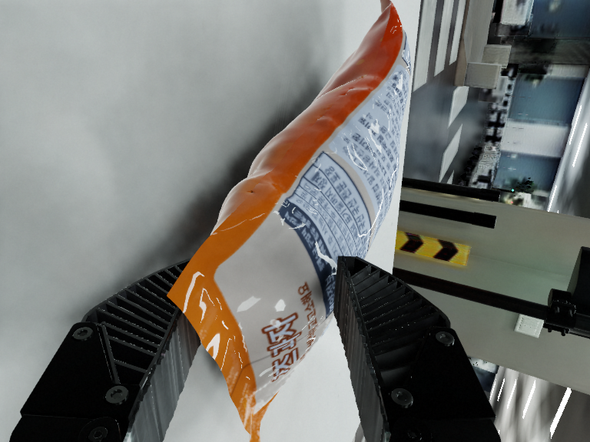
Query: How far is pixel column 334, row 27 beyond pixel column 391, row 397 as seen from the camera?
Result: 7.1 inches
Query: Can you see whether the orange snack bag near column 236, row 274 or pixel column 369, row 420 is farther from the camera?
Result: the orange snack bag near column 236, row 274
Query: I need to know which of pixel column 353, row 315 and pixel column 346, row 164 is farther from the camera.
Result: pixel column 346, row 164
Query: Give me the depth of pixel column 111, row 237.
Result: 5.9 inches
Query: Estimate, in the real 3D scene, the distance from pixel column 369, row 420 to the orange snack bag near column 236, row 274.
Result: 2.3 inches
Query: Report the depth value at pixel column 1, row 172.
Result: 4.4 inches
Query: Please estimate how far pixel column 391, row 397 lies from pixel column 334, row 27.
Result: 9.8 inches
